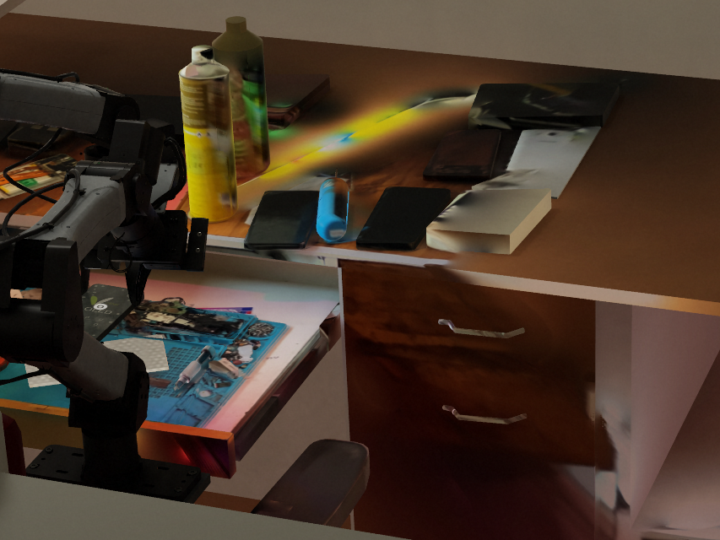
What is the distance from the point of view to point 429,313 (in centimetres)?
309.1

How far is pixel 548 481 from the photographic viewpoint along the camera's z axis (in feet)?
10.291

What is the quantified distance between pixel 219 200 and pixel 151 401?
0.347 m

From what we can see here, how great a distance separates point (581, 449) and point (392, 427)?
0.261 m

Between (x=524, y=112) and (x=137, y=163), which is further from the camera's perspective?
(x=524, y=112)

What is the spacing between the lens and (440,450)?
3.177m

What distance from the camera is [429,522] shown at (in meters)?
3.234

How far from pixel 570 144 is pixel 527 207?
273mm

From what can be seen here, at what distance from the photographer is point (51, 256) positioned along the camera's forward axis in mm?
2467

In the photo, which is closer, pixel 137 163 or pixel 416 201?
pixel 137 163

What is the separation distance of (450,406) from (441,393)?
0.020 metres

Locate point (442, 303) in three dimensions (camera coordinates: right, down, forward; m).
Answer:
(0.106, 0.043, 3.077)

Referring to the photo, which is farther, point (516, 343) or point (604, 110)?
point (604, 110)

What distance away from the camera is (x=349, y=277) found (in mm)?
3110

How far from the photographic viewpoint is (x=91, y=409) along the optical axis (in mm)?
2762

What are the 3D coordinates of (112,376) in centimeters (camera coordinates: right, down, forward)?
(-27.6, 11.9, 267.9)

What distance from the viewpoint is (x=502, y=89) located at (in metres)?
3.538
